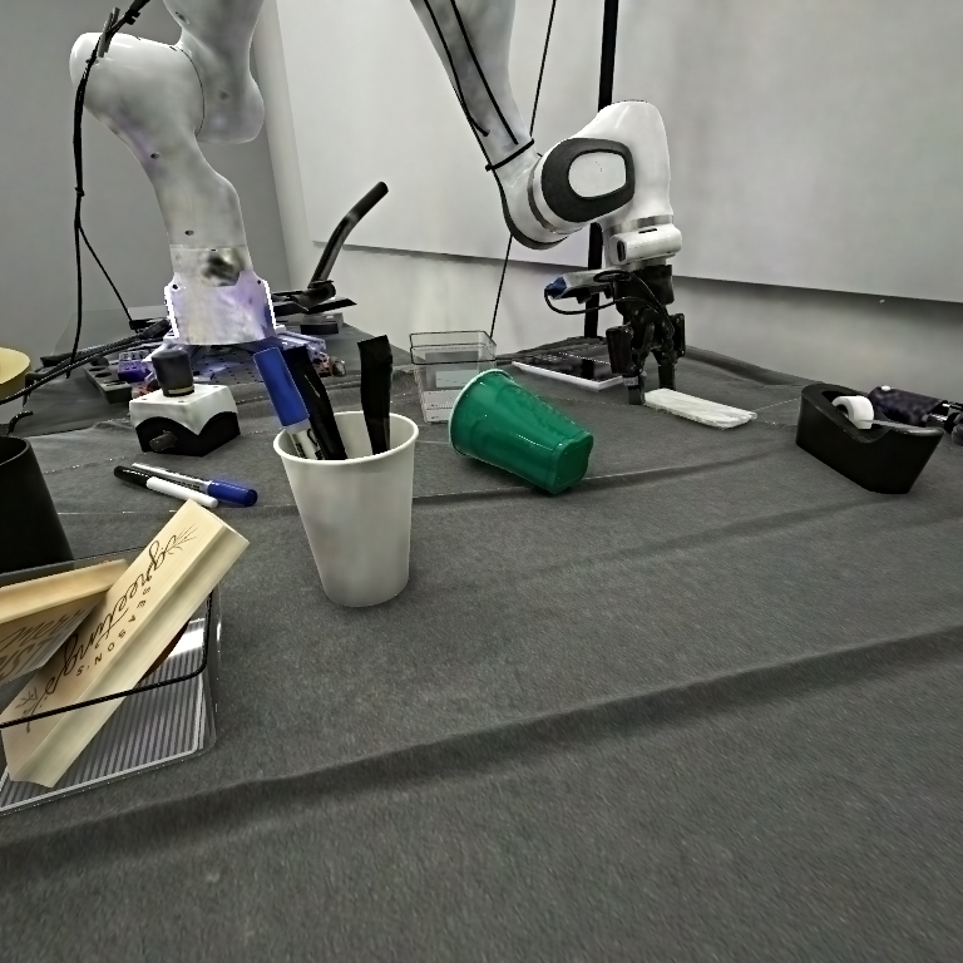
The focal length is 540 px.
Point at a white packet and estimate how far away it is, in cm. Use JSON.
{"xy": [722, 415], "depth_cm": 65.3}
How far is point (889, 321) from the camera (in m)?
0.709
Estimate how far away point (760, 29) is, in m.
0.738
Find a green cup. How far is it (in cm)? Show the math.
Location: (479, 428)
Opposite edges: (454, 402), (589, 456)
Size in pixels = sqrt((589 - 454)^2 + (456 - 402)^2) = 145 px
Real size: about 13.9 cm
Depth = focal length * real size / size in pixels = 540 * 13.9 / 145 = 51.8 cm
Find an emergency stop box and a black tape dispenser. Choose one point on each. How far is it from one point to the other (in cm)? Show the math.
Emergency stop box: at (186, 419), depth: about 57.7 cm
Black tape dispenser: at (885, 455), depth: about 48.2 cm
Offset across the image: about 67.2 cm
Depth offset = 57.7 - 48.2 = 9.5 cm
Distance = sqrt(offset across the image^2 + depth offset^2) = sqrt(67.2^2 + 9.5^2) = 67.9 cm
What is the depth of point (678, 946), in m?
0.194
